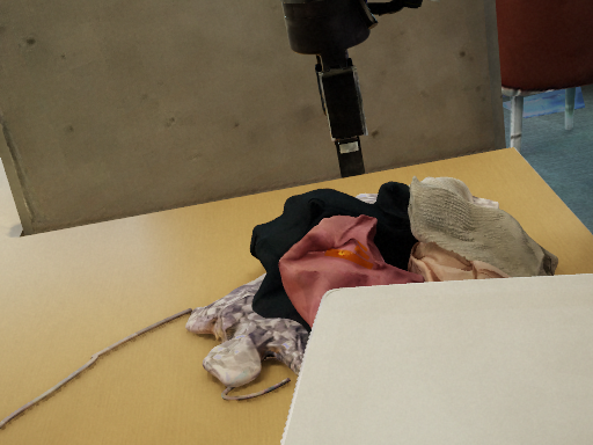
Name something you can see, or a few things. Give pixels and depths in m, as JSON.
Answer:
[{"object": "light grey cloth", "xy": [455, 213], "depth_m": 0.967}, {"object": "thin greyish cord", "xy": [100, 354], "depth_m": 1.040}]

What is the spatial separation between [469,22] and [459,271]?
0.55m

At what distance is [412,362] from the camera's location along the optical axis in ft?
2.17

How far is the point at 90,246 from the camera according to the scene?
4.383 ft

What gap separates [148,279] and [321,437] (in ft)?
2.14

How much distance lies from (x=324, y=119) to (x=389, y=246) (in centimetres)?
40.7

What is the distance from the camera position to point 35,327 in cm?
113.5

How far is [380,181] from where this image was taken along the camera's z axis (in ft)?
4.52

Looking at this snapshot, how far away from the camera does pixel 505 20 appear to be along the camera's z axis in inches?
107.28

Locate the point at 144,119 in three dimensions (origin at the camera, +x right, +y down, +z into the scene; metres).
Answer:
(-0.225, -0.151, 1.355)

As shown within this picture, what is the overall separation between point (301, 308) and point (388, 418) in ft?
1.12

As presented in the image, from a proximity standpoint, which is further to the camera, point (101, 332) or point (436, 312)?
point (101, 332)

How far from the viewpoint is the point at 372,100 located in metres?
1.37

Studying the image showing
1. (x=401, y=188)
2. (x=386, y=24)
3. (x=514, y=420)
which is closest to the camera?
(x=514, y=420)

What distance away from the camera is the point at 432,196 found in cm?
97.0

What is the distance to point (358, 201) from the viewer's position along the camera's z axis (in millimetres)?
1064

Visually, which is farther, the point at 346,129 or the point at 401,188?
the point at 401,188

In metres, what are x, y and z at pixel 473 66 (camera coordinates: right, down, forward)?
(0.262, -0.231, 1.361)
